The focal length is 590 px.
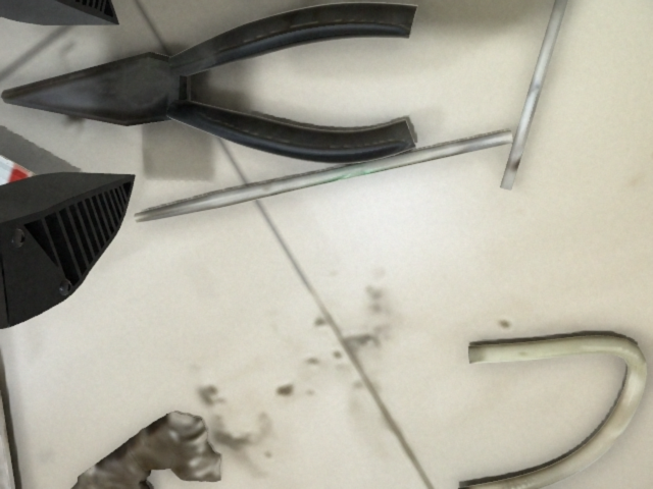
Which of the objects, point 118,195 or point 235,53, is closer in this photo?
point 118,195

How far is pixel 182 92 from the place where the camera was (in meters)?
0.221

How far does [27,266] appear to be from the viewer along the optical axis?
5.03 inches

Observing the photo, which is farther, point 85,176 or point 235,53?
point 235,53

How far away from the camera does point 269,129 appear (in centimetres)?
21.6

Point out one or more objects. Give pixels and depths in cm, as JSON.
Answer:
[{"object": "beige tube", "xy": [633, 390], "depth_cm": 22.3}, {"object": "long thin metal rod", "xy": [530, 103], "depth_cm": 20.7}, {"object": "black needle nose pliers", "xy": [168, 87], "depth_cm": 22.1}]

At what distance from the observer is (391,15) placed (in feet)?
0.657

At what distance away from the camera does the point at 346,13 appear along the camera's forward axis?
202 millimetres

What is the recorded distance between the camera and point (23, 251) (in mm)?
127

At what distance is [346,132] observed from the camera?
21.5 cm

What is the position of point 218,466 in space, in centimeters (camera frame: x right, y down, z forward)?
(-4.8, 9.9, 26.6)

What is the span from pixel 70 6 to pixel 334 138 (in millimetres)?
97

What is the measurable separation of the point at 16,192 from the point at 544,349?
18.5 centimetres

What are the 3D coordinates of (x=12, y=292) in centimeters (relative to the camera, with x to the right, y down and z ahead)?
(-6.5, 1.0, 12.4)

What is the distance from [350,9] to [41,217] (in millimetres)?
124

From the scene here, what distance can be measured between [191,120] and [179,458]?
0.149 m

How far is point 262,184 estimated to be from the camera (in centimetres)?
22.8

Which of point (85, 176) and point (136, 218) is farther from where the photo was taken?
point (136, 218)
